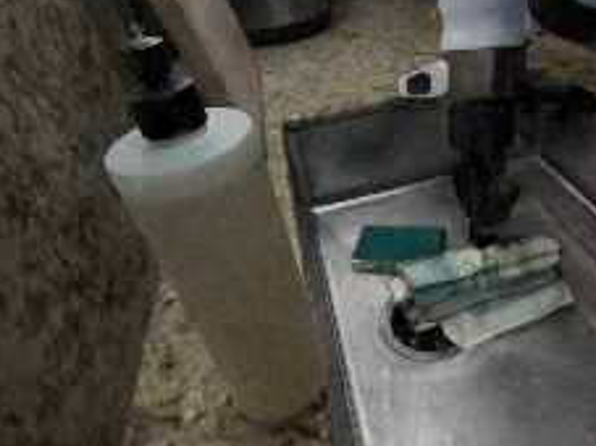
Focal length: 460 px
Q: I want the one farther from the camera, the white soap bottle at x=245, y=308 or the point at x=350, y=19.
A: The point at x=350, y=19
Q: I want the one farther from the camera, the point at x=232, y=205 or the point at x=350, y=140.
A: The point at x=350, y=140
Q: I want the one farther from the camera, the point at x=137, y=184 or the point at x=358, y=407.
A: The point at x=358, y=407
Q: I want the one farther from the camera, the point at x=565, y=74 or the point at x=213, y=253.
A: The point at x=565, y=74
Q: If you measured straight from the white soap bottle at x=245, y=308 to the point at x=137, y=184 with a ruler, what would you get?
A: 75 millimeters
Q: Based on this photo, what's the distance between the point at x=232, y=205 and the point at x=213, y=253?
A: 23 millimeters
